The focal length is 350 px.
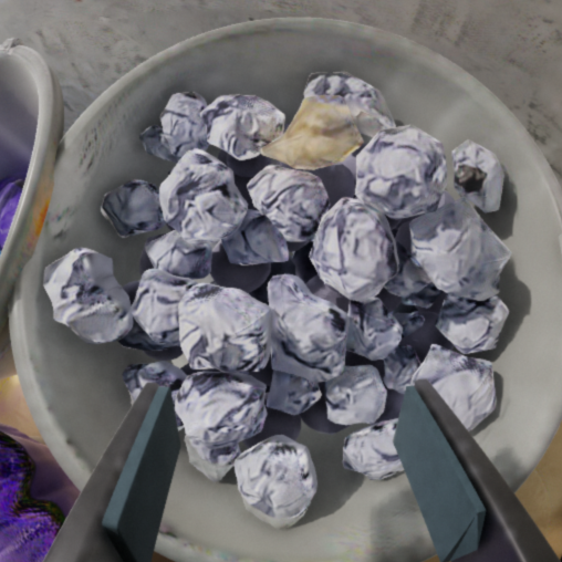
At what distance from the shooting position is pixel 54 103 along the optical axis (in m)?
0.157

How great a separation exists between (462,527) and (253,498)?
116mm

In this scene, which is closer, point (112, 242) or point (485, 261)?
point (485, 261)

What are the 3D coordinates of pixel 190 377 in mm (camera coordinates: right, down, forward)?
(-43, 46, 158)

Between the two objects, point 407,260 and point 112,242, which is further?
point 112,242

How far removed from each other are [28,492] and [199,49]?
30.7 centimetres

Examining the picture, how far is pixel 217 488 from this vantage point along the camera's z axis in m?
0.163

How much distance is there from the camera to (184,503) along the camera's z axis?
0.141 m

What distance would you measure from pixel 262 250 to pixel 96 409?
12.4 centimetres

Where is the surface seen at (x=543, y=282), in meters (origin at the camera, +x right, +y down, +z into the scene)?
(0.152, 0.000, 0.163)

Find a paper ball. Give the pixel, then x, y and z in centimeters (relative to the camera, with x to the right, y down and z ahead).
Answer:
(211, 341), at (-2.7, 2.4, 13.6)

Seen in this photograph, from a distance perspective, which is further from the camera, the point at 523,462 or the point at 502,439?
the point at 502,439

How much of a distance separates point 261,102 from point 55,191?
12.2 centimetres

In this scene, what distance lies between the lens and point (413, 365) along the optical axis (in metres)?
0.187

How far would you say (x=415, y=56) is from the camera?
0.587ft

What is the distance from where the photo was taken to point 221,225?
167 millimetres

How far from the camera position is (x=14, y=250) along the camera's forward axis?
135mm

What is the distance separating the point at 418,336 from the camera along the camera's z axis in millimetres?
197
